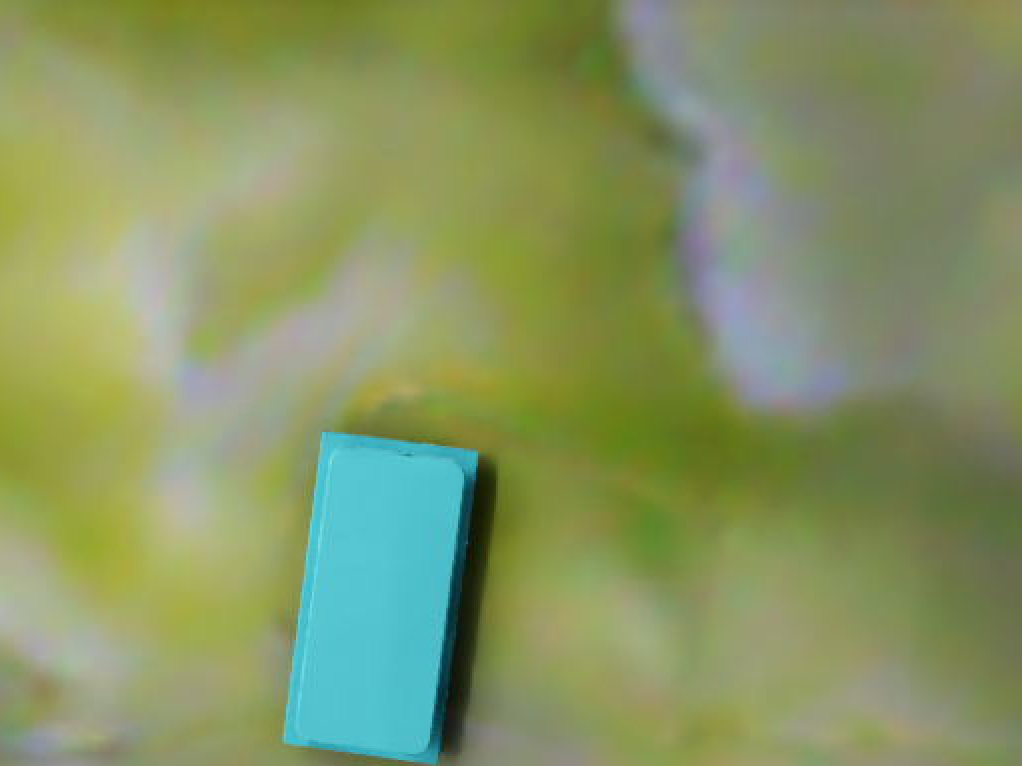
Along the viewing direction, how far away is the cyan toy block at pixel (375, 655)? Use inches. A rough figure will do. 5 inches
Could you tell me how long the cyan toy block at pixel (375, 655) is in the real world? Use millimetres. 31 millimetres
